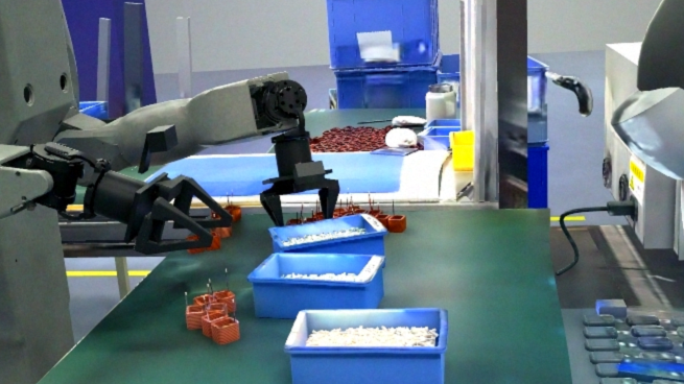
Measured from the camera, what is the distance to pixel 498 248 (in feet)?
4.461

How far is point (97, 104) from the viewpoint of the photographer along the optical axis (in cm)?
285.3

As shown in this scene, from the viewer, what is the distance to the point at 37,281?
1.382 metres

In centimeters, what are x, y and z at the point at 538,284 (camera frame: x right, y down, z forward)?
(26.8, 12.6, 120.6)

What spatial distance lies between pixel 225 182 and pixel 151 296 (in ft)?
2.059

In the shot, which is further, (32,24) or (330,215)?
(330,215)

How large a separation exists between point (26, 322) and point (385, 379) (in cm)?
68.9

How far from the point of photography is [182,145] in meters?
1.464

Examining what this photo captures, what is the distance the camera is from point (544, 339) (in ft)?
3.395

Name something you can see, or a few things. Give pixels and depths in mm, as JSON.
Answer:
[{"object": "blue tray", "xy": [392, 363], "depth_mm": 900}]

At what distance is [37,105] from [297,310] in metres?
0.500

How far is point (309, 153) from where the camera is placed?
4.575 ft

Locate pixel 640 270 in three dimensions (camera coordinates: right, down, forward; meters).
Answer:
(0.459, 0.121, 1.362)

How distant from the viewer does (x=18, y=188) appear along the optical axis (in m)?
1.037

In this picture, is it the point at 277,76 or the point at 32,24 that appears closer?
the point at 32,24

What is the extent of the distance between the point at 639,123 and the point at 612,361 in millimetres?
284

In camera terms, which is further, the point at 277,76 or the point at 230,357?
the point at 277,76

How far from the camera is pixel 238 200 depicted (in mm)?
1697
